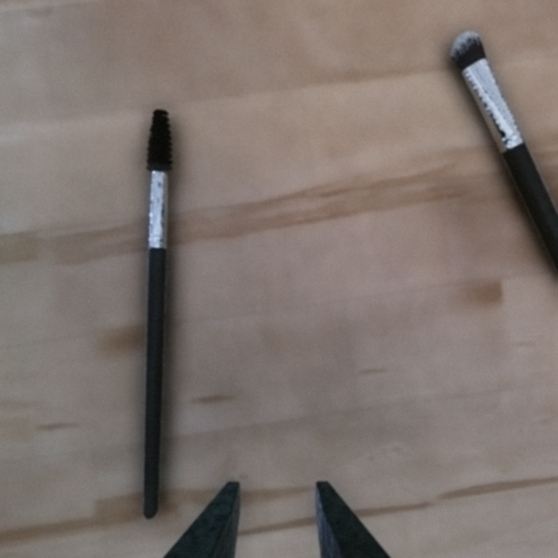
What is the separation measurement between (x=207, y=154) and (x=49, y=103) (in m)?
0.066

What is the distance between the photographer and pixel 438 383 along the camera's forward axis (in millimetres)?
114

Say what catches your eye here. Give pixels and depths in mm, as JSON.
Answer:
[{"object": "makeup brush", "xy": [158, 255], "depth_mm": 104}]

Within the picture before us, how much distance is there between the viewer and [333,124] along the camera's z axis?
4.46 inches

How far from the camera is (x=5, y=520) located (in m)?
0.110

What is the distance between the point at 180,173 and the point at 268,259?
49 millimetres

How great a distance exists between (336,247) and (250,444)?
0.087 meters

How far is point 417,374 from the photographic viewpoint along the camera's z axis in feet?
0.373

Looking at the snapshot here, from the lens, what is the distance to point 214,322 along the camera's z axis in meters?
0.112

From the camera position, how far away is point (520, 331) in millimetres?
114

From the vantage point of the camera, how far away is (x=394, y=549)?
113 mm

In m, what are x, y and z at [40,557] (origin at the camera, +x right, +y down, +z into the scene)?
(-0.095, 0.110, 0.110)

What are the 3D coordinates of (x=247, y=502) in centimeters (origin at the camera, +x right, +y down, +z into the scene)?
(-1.3, 9.0, 11.2)

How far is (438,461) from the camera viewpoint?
0.114m

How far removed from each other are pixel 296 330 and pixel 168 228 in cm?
6.6
